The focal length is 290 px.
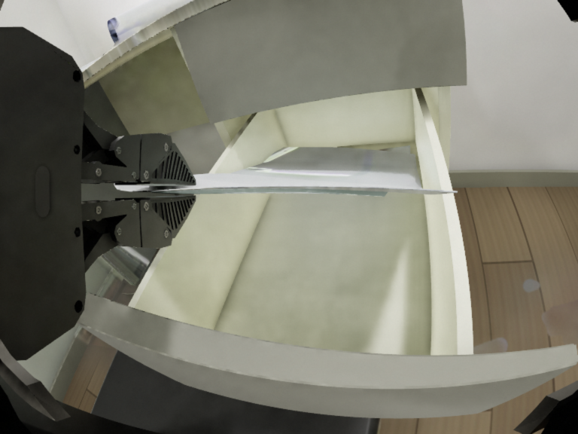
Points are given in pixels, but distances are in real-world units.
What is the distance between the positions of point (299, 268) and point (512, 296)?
0.71 metres

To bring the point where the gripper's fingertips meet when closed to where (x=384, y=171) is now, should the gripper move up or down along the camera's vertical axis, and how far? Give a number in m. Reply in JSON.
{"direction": "up", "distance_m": 0.042}

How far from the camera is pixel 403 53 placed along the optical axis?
24.3 cm

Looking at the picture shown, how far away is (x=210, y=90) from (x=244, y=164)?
0.404 feet

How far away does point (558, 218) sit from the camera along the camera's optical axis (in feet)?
2.34

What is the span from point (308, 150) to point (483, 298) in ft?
2.14

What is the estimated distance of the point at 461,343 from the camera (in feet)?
0.42

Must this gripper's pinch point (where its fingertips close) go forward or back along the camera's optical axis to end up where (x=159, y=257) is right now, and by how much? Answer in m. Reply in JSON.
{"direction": "forward", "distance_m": 0.058}

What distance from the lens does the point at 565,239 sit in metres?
0.65

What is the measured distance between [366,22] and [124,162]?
0.834 feet

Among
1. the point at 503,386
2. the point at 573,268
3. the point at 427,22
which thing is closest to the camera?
the point at 503,386

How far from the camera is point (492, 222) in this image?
820 millimetres

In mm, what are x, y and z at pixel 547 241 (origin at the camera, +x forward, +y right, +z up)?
(683, 872, -83)

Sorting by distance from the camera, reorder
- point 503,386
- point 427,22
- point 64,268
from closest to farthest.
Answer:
1. point 64,268
2. point 503,386
3. point 427,22

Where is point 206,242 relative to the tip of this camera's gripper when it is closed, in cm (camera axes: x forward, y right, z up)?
(12.4, -1.5, -5.0)

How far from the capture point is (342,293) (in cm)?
31.5

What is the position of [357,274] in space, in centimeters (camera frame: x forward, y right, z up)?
(32.6, 8.0, -6.8)

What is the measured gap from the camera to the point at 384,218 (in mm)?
372

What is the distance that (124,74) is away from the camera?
2.867ft

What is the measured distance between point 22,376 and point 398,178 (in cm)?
35.8

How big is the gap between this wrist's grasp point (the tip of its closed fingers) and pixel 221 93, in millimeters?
178

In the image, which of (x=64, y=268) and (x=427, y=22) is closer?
(x=64, y=268)

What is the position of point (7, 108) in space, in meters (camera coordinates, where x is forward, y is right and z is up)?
(0.039, -0.064, 0.025)

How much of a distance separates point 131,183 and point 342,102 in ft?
1.35

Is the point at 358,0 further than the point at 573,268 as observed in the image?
No

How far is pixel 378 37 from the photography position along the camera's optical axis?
238 millimetres

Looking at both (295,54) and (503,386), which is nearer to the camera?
(503,386)
